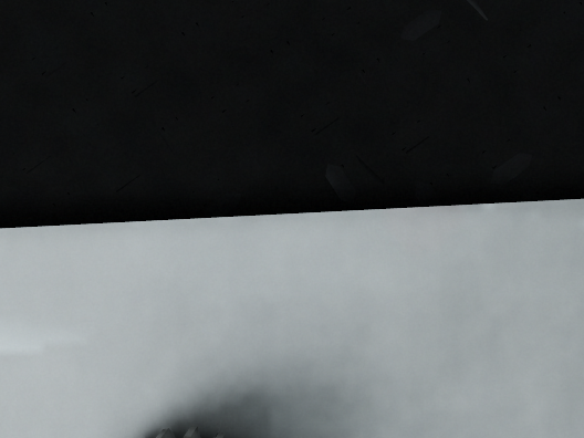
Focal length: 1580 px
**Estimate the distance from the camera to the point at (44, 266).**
around 19.7 cm

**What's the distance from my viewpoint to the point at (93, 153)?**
around 20.3 cm

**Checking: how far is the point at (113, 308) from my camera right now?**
around 19.7 cm

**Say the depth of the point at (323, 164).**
around 20.2 cm

